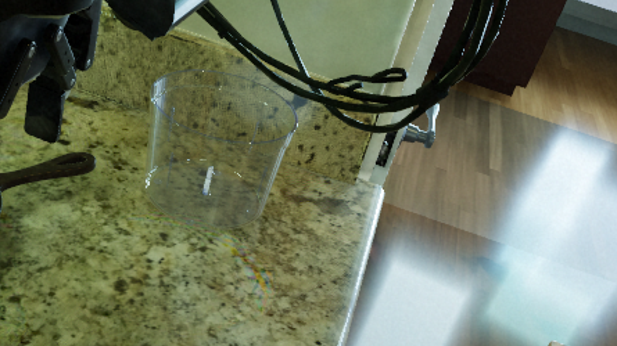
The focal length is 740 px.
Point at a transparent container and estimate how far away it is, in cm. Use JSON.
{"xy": [208, 133], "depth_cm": 75.2}
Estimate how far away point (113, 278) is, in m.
0.60
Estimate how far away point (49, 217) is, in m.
0.64
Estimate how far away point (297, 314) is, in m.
0.62
